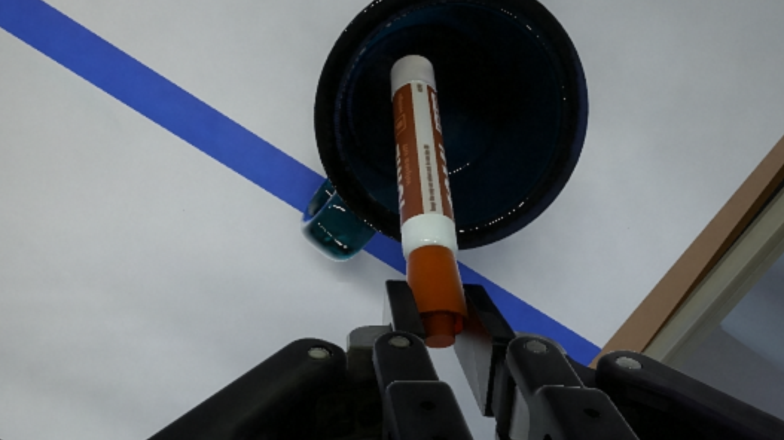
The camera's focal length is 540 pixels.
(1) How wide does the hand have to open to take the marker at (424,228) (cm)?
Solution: 1.7 centimeters
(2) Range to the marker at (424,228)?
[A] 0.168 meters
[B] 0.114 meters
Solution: A
